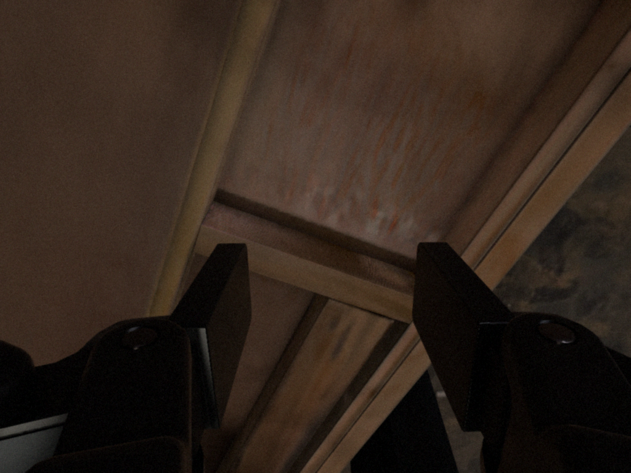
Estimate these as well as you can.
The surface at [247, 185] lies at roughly 0.277 m from the camera.
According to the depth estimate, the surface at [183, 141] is 0.220 m from the camera.
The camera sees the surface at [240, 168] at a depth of 0.271 m.
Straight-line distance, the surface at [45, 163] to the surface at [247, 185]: 0.118 m.
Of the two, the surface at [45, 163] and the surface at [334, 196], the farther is the surface at [334, 196].
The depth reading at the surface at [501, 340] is 0.062 m.
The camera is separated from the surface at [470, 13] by 0.224 m.
